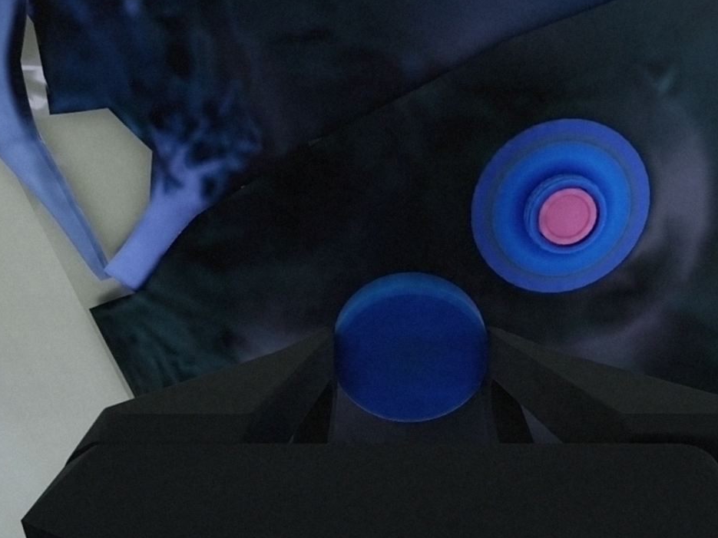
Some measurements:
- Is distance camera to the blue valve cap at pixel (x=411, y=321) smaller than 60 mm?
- no
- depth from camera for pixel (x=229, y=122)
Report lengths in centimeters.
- 16.5 cm
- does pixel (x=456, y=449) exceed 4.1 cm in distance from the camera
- yes
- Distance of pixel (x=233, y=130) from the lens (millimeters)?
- 166 mm
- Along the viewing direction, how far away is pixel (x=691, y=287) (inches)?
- 6.8 in
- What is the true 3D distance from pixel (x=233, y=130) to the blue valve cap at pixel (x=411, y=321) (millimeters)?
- 77 mm
